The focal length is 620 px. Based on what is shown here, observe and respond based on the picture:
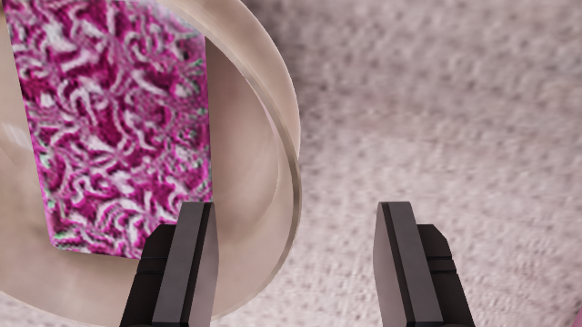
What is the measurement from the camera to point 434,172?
211 mm

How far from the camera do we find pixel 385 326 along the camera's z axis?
0.445 ft

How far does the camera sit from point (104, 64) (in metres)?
0.17

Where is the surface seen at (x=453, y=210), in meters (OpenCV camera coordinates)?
(0.057, 0.016, 0.219)

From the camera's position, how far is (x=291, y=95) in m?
0.17

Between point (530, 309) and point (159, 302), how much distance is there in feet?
0.57

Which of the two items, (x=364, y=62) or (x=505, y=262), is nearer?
(x=364, y=62)

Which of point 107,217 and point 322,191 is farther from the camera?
point 322,191

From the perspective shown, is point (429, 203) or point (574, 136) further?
point (429, 203)

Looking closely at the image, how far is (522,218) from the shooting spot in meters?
0.22

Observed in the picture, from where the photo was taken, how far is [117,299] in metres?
0.20

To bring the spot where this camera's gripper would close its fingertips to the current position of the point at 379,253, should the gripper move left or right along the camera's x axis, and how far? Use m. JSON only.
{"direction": "right", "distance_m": 0.019}

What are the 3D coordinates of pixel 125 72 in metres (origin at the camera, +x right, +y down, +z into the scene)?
(-0.047, -0.026, 0.175)

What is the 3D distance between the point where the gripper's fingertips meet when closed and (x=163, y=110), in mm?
62

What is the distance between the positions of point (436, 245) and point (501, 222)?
0.313 feet

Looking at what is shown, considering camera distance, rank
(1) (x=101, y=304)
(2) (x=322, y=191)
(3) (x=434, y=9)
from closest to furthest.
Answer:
1. (3) (x=434, y=9)
2. (1) (x=101, y=304)
3. (2) (x=322, y=191)

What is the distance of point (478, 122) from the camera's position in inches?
7.79

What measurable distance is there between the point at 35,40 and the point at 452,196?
142mm

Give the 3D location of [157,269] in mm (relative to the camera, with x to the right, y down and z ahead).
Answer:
(-27, 22, 128)

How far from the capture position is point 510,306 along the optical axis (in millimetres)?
241

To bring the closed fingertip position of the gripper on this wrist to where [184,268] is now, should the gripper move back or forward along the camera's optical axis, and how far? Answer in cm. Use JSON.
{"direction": "back", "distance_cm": 2.1}

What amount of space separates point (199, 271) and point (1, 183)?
0.382 ft

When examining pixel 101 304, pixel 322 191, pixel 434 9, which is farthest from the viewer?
pixel 322 191

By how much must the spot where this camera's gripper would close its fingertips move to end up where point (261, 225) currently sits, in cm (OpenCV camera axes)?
(-1.0, -0.1, 4.0)

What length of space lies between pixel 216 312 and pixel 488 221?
0.331 feet

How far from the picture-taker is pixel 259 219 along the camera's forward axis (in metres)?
0.20

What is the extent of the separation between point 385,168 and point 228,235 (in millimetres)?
58
